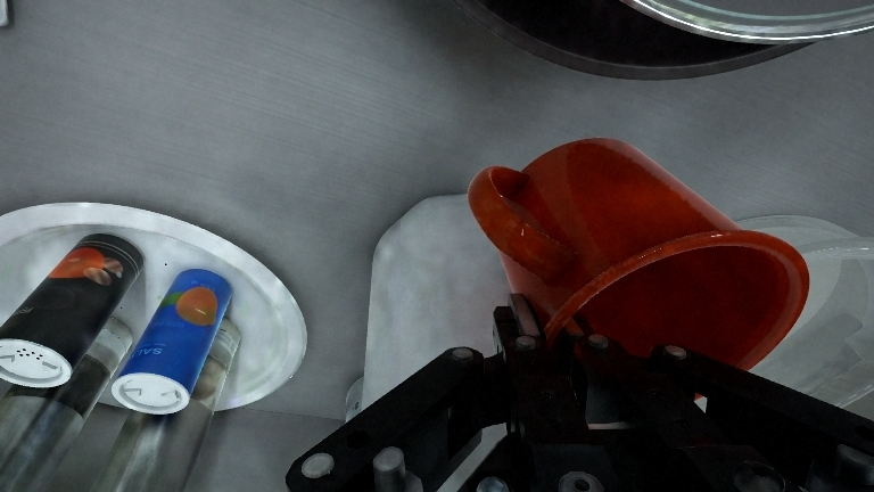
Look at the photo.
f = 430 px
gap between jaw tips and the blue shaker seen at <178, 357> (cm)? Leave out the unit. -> 21.3
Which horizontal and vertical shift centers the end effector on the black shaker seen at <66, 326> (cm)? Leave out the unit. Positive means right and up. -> (-23.7, -3.5)
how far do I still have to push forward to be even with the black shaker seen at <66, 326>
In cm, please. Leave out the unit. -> 5.9
